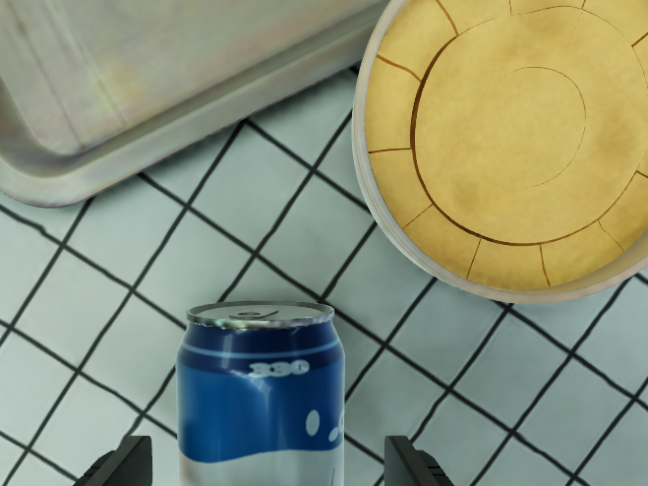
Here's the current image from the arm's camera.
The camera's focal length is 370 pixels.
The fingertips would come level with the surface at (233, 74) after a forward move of 0.032 m.
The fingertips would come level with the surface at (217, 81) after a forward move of 0.032 m.
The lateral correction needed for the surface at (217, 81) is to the left.
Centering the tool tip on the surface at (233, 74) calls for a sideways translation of 0.017 m left.
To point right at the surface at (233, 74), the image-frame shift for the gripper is up.
